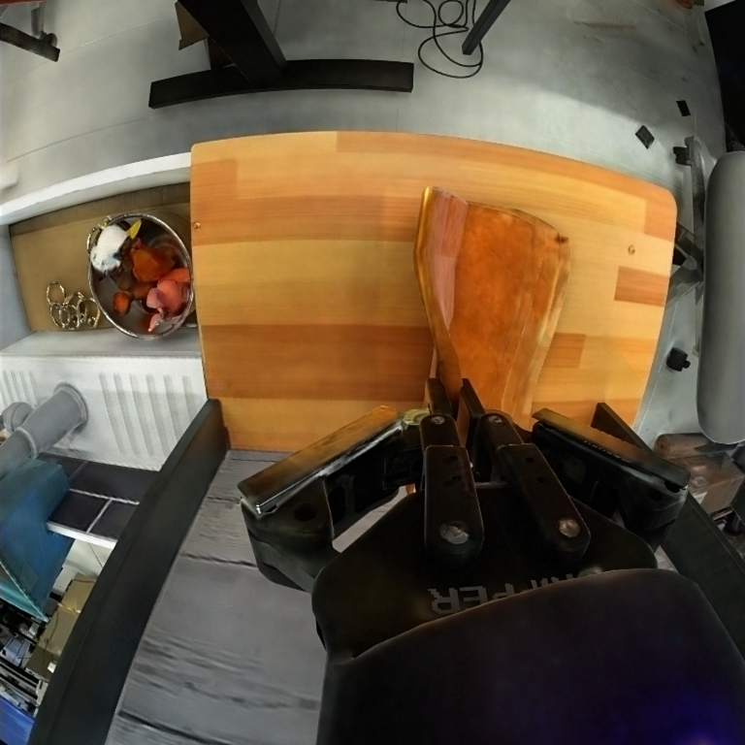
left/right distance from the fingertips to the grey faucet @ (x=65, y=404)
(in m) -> For the grey faucet @ (x=65, y=404): 0.320 meters to the left.
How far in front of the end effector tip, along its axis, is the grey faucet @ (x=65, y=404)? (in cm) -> 6.3 centimeters.
